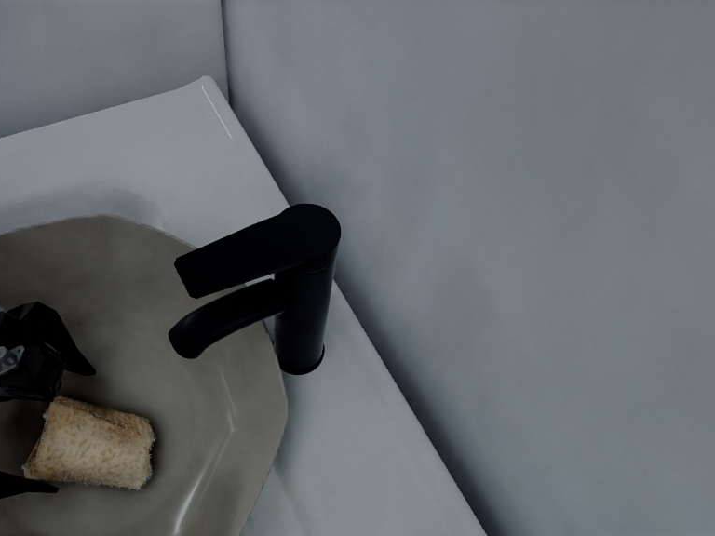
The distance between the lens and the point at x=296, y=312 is 0.43 meters.
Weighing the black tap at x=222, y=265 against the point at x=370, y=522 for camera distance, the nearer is the black tap at x=222, y=265.
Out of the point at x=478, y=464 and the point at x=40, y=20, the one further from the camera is the point at x=40, y=20.
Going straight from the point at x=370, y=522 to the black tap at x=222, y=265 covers 0.23 meters.
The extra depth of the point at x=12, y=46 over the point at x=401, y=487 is 0.13 meters.
